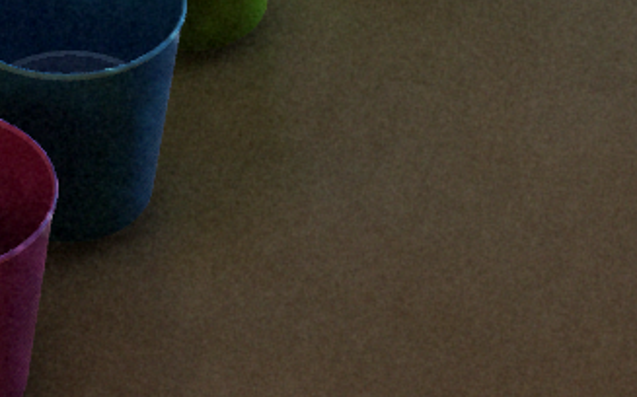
Between the blue plastic cup at pixel x=51, y=43 and the point at x=478, y=218, how far is it in m?
around 0.15 m

Between the point at x=330, y=123 and the point at x=215, y=82, how far is it in m?
around 0.04 m

Between the point at x=394, y=362 and the point at x=357, y=236, how far is it in m?
around 0.06 m

Between the point at x=228, y=53 and the point at x=386, y=119, how far is it in m?
around 0.06 m

How far into the scene is the blue plastic cup at pixel x=51, y=43, counting from the camera in m?
around 1.18 m

Depth reading at the point at x=394, y=362 in m?
around 1.13 m

